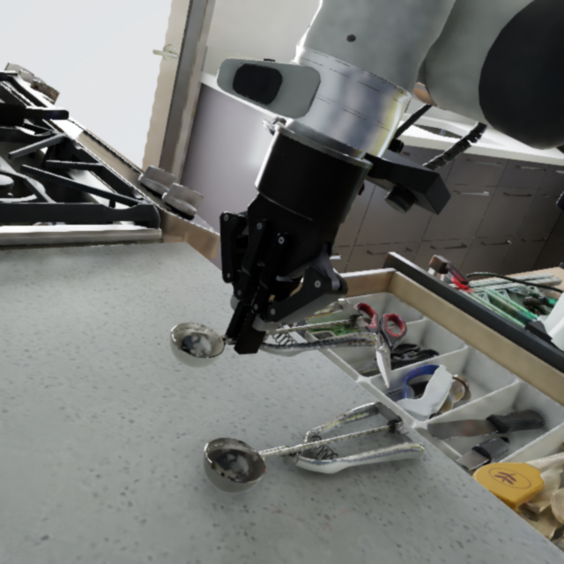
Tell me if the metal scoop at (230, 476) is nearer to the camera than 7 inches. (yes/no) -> no
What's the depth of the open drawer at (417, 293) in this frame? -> I'd estimate 41 inches.
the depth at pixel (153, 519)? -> About 14 inches from the camera.
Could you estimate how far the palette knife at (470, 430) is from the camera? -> I'd say 30 inches.
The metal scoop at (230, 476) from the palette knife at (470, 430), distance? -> Straight line: 18 inches.
